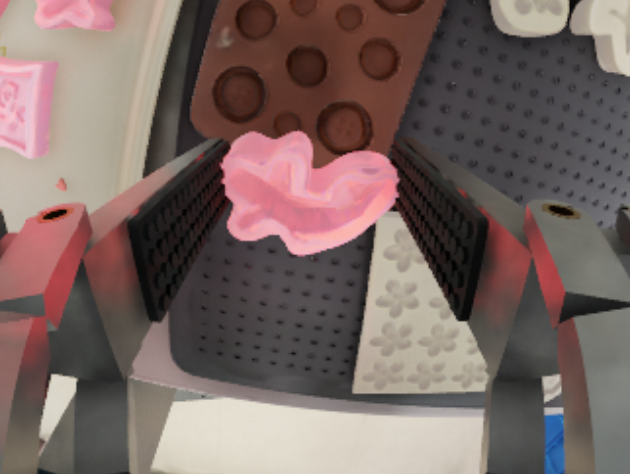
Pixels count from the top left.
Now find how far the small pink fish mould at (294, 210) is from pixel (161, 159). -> It's about 12 cm.
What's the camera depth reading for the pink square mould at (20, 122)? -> 19 cm.
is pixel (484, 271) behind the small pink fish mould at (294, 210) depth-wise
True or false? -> False
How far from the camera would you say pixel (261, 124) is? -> I'd estimate 20 cm.
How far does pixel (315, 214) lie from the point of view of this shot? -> Depth: 13 cm.
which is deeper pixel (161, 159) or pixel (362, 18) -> pixel (161, 159)
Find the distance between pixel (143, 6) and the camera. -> 17 cm.
